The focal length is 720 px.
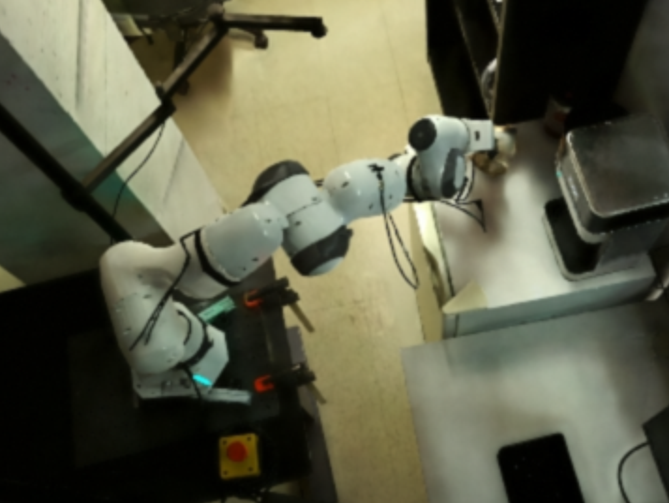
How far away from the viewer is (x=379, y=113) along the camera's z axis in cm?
292.4

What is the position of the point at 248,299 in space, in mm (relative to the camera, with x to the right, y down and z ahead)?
(-198, 110, 1689)

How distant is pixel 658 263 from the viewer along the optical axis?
5.919 feet

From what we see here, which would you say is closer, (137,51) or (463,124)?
(463,124)

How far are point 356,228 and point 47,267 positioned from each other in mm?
1109

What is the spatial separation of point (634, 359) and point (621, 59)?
72.7cm

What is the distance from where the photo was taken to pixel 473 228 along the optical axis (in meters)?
1.762

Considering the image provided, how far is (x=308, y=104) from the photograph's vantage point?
2.987 metres

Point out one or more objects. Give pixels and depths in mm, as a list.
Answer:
- coffeemaker (615,218): 1367 mm
- yellow emergency stop box (233,449): 1471 mm

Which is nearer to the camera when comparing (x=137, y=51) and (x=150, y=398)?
(x=150, y=398)

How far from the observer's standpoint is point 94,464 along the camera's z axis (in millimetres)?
1612

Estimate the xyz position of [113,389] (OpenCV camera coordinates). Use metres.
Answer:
(-0.497, 0.310, 1.664)

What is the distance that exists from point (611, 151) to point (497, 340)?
585mm

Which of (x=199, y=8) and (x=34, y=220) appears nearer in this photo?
(x=34, y=220)

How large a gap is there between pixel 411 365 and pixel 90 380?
29.54 inches

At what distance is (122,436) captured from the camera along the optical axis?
1618mm

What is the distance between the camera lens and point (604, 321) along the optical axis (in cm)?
176.0

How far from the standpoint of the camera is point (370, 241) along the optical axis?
2.704 m
